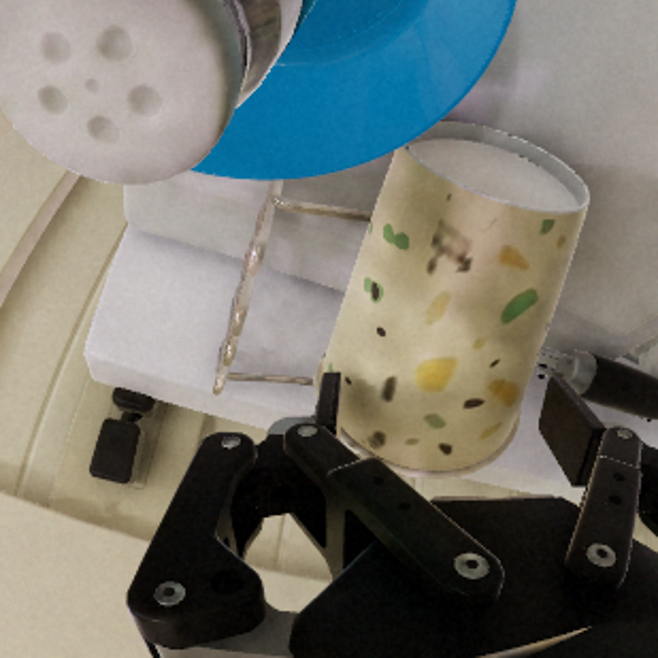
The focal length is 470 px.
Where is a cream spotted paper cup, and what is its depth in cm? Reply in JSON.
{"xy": [437, 231], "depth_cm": 11.5}
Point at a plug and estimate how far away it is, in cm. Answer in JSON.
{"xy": [124, 467], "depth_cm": 22.9}
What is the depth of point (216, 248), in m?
0.222
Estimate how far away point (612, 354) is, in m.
0.249
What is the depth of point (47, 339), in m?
0.272
